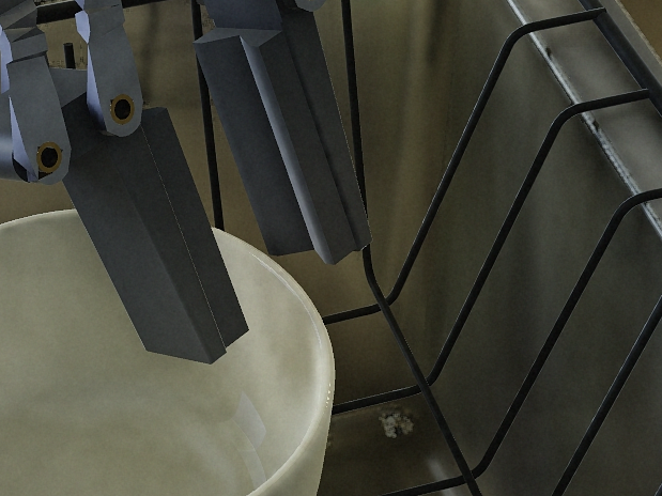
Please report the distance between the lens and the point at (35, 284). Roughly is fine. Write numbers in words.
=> Fifty-two centimetres.
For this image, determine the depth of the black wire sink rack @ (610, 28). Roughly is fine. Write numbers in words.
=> Fifty-three centimetres.
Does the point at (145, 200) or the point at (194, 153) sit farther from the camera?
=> The point at (194, 153).
